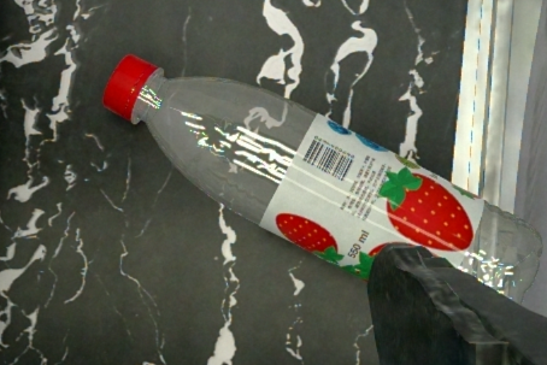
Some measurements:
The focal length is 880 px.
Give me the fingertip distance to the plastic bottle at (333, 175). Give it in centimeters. 28.4
